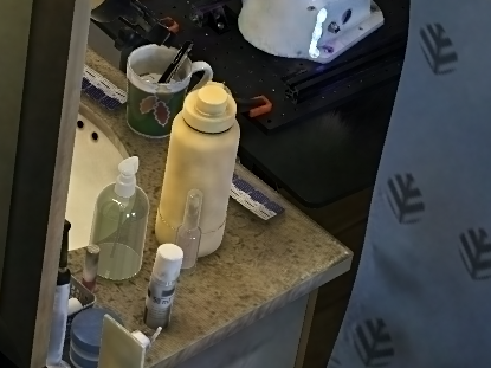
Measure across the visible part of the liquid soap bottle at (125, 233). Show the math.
Real size ≈ 7.2 cm
Opposite edges: (91, 229), (145, 236)
Size in pixels = √((145 - 91)² + (236 - 229)²) = 54 px
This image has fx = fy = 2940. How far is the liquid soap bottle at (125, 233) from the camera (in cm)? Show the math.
Distance = focal length · real size / size in pixels = 2940 · 7.2 / 54 = 392.0 cm
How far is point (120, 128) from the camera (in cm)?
418.3
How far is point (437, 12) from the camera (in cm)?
287.5
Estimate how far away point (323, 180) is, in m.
4.15
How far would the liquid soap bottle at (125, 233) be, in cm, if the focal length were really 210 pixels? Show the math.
Distance = focal length · real size / size in pixels = 210 · 7.2 / 54 = 28.0 cm
